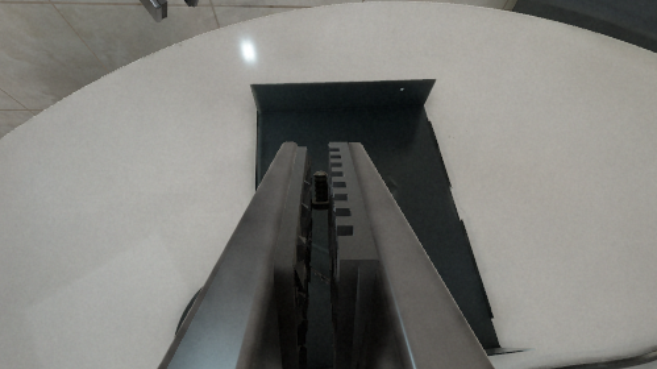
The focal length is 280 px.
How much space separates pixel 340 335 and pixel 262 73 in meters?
0.328

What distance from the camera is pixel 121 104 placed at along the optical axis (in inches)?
11.55

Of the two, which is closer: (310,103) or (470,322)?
(470,322)

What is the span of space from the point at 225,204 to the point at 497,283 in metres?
0.232

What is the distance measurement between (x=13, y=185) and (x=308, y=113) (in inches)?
10.47

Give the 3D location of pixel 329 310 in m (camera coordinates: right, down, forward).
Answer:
(0.001, 0.093, 0.210)

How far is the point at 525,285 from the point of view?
22.4 cm

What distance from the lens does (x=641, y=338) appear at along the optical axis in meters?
0.209

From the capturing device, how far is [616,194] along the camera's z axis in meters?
0.264

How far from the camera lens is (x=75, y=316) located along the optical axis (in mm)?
205

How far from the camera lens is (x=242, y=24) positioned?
1.171 ft

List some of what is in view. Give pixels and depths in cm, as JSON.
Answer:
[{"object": "black screw", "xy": [320, 189], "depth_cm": 6.6}]

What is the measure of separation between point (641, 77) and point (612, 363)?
33.9cm

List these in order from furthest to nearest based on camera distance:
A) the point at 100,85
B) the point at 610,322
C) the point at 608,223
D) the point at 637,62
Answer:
the point at 637,62
the point at 100,85
the point at 608,223
the point at 610,322

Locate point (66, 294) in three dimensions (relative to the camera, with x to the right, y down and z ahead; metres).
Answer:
(-0.193, 0.081, 0.211)

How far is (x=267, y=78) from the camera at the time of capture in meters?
0.317

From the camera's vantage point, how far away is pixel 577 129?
0.975ft
